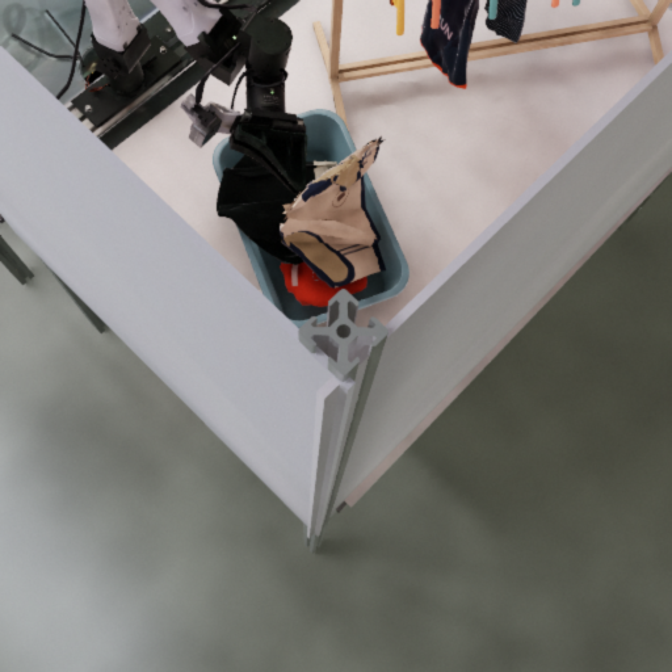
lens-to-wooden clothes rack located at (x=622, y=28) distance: 4.9 feet
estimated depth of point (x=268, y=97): 3.8 feet
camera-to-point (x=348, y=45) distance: 5.0 feet
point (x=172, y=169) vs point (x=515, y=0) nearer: point (x=515, y=0)
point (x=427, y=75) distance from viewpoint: 4.9 feet
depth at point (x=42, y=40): 4.9 feet
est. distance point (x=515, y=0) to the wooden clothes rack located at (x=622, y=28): 1.5 feet
